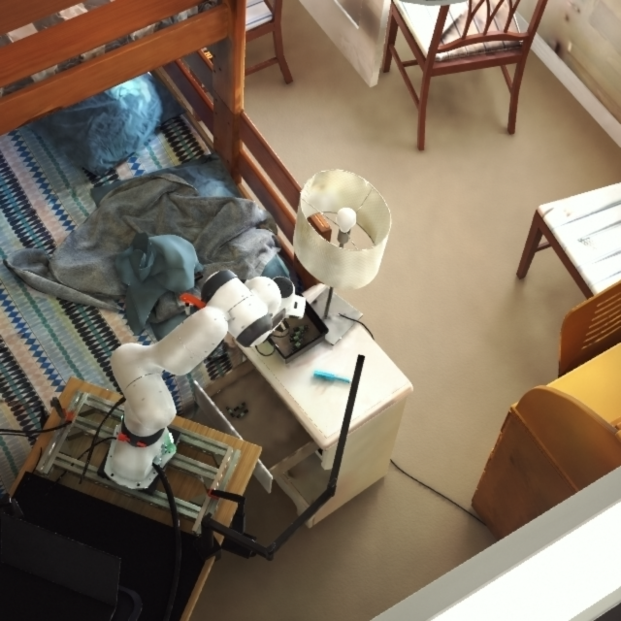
Of the table lamp at (343, 192) and the chair at (441, 40), the one with the larger depth is the chair.
The camera sees the blue cloth at (145, 267) at a depth of 14 ft.
A string stretched from the table lamp at (343, 192) to the chair at (441, 40) would measure 5 ft.
The range from the camera to pixel (347, 575) is 15 ft.
Pixel (277, 557) appears at a camera distance of 15 ft.
The straight-line distance between pixel (115, 246) and pixel (194, 210) is 1 ft.
The distance of the blue cloth at (145, 267) from pixel (379, 481) is about 4 ft.
